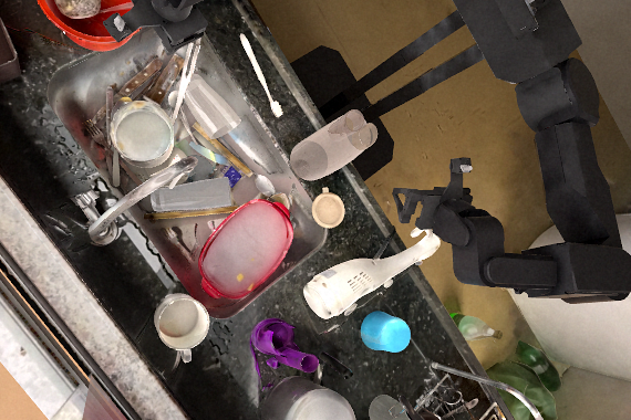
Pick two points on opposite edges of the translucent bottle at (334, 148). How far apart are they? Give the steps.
Physical size ≈ 8.4 cm
Opposite edges: (321, 128), (345, 165)
Size in the image = √((345 - 321)² + (165 - 128)²) = 44 px
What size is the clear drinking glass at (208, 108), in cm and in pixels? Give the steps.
Physical size ≈ 13.5 cm
Opposite edges: (189, 85), (228, 132)
Size in the image = √((228 - 189)² + (132 - 85)²) = 61 px
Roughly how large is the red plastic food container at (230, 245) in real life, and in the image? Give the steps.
Physical size ≈ 24.6 cm
Opposite edges: (204, 290), (286, 208)
Size in the image = √((286 - 204)² + (290 - 208)²) = 116 px
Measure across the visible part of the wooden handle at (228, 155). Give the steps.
Physical size ≈ 17.1 cm
Opposite edges: (193, 124), (251, 175)
Size in the image = √((251 - 193)² + (175 - 124)²) = 77 px
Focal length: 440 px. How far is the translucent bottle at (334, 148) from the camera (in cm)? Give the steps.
Distance = focal length · physical size / size in the image = 440 · 8.4 / 44 = 84.0 cm
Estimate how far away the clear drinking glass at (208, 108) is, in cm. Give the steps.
Distance = focal length · physical size / size in the image = 440 · 13.5 / 61 = 97.4 cm
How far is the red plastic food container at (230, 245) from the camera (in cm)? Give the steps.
Distance = focal length · physical size / size in the image = 440 · 24.6 / 116 = 93.3 cm
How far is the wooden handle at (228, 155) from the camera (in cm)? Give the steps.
Distance = focal length · physical size / size in the image = 440 · 17.1 / 77 = 97.7 cm
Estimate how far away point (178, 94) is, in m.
0.967
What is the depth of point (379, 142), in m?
2.025
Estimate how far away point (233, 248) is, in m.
0.929
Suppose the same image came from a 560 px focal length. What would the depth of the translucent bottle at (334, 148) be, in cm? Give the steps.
Distance = focal length · physical size / size in the image = 560 · 8.4 / 44 = 106.9 cm
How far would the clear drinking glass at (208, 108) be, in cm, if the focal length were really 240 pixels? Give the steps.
Distance = focal length · physical size / size in the image = 240 · 13.5 / 61 = 53.1 cm
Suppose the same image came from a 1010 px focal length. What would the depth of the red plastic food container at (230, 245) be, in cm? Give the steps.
Distance = focal length · physical size / size in the image = 1010 · 24.6 / 116 = 214.2 cm
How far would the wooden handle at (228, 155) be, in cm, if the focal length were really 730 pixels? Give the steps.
Distance = focal length · physical size / size in the image = 730 · 17.1 / 77 = 162.1 cm
